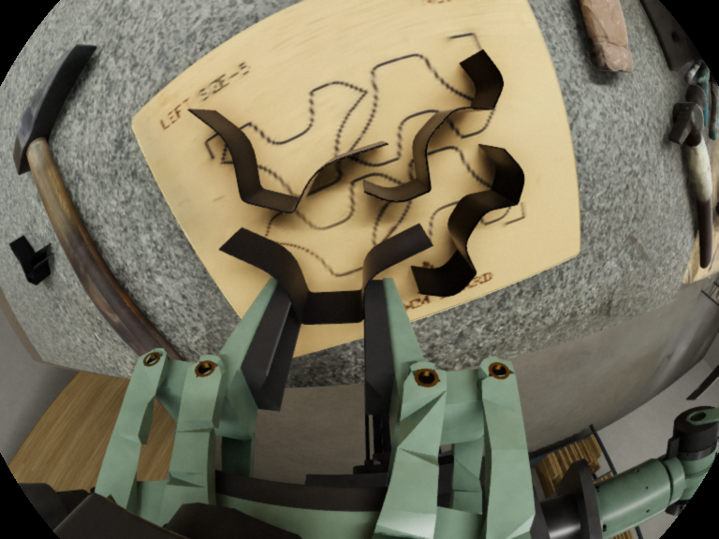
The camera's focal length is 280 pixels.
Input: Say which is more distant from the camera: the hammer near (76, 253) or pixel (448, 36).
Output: hammer near (76, 253)
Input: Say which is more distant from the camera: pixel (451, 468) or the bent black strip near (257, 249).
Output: pixel (451, 468)
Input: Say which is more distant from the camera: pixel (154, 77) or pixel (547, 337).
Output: pixel (547, 337)
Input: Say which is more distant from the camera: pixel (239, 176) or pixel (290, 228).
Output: pixel (290, 228)
